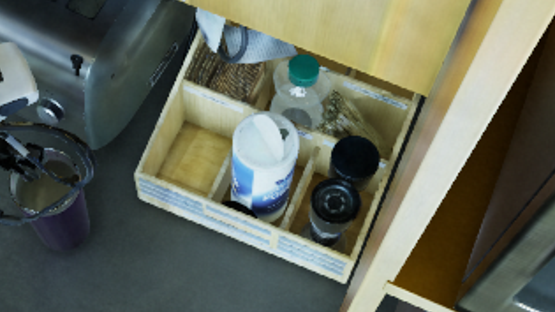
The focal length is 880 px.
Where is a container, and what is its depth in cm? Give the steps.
Position in the image: (363, 157)
Endpoints: (333, 149), (375, 172)
Apparent size = √((375 - 333)² + (172 - 149)²) = 48 px
True size ≈ 5.7 cm
Distance = focal length × true size / apparent size = 880 × 5.7 / 48 = 104.5 cm
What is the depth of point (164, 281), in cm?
114.5
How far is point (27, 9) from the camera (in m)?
1.070
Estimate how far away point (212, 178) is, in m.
1.197
